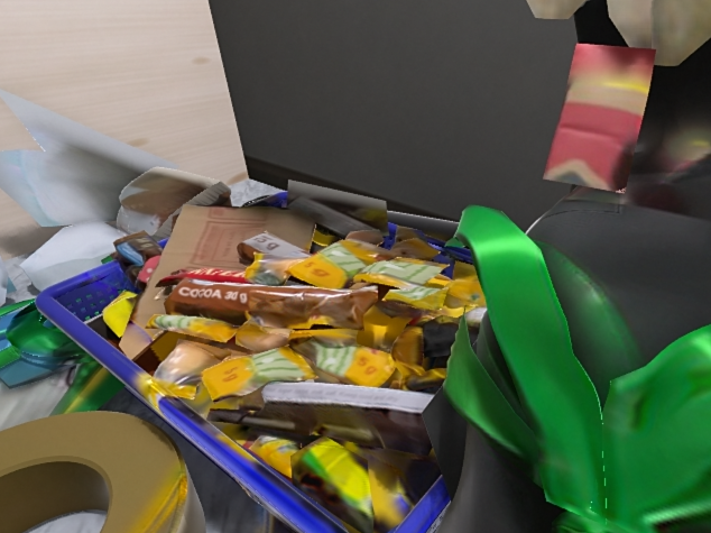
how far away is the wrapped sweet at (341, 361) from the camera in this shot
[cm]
As far as I can tell, the wrapped sweet at (341, 361) is 26.2 cm from the camera.
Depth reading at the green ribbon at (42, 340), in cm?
Relative to the camera, the green ribbon at (42, 340) sits at a depth of 40.2 cm.
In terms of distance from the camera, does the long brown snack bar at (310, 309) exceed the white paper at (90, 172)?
No
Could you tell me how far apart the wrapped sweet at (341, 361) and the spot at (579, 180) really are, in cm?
The 3D distance between the wrapped sweet at (341, 361) and the spot at (579, 180) comes to 16.5 cm.
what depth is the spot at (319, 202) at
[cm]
The z-distance from the camera to the spot at (319, 202) is 41.8 cm.
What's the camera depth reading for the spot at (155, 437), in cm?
The distance from the camera to the spot at (155, 437) is 26.6 cm.
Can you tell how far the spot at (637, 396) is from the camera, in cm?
The camera is separated from the spot at (637, 396) by 10.0 cm.
